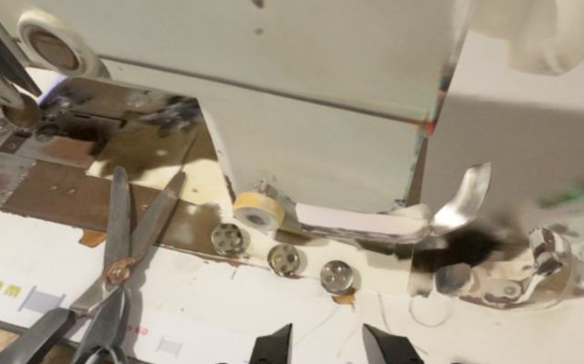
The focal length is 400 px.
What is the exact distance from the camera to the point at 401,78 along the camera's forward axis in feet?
0.61

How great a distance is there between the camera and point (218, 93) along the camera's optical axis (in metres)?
0.24

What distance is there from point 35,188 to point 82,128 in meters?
0.08

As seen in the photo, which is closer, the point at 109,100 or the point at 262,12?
the point at 262,12

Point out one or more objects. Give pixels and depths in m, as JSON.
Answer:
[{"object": "yellow rimmed wheel", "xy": [243, 209], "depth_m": 0.279}, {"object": "dark grey scissors", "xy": [122, 258], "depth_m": 0.317}, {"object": "sewing machine lever", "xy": [467, 199], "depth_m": 0.241}, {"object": "shiny metal sewing attachment", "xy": [549, 277], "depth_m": 0.282}, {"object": "metal bobbin", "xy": [335, 273], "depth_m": 0.294}]

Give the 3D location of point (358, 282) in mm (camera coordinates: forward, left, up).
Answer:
(299, -50, -76)

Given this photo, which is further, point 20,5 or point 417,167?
point 417,167

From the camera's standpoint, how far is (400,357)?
13.8cm

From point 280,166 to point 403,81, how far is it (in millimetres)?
108

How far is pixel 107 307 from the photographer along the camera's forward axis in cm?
29.2

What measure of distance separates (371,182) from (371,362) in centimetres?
11.6

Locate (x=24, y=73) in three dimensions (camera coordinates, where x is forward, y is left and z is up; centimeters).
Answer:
(27.6, 17.8, 7.2)

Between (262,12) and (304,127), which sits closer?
(262,12)

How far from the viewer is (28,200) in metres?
0.37

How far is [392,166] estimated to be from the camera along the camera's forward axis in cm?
23.3

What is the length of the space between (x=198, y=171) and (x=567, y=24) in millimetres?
295

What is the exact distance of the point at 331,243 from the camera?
1.049 ft

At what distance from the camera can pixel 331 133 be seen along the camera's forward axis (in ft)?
0.76
